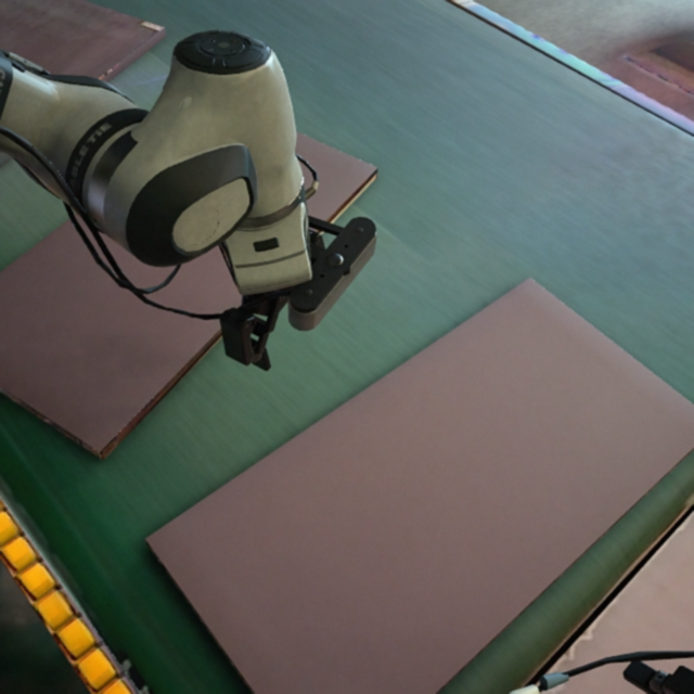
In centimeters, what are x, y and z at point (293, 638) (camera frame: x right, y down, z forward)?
(-5.2, 28.4, 73.4)

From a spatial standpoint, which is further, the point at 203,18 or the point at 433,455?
the point at 203,18

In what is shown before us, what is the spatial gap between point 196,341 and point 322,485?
25.6cm

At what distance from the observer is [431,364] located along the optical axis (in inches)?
37.16

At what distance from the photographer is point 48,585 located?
725mm

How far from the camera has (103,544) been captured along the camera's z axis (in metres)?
0.805

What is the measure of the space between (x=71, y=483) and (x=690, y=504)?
28.43 inches

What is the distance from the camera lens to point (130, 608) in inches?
30.12

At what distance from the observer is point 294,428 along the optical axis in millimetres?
903

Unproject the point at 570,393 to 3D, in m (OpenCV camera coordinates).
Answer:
(0.276, 0.057, 0.927)

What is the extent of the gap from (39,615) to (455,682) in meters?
0.405

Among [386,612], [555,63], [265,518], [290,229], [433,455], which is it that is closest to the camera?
[290,229]

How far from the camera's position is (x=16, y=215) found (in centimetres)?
110.3

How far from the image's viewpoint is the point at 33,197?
44.38 inches

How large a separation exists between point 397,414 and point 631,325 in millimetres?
368

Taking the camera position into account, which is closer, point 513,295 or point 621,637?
point 621,637

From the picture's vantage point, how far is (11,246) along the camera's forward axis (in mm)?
1064

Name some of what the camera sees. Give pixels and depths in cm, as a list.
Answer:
- brown panel [505, 487]: 84.4 cm
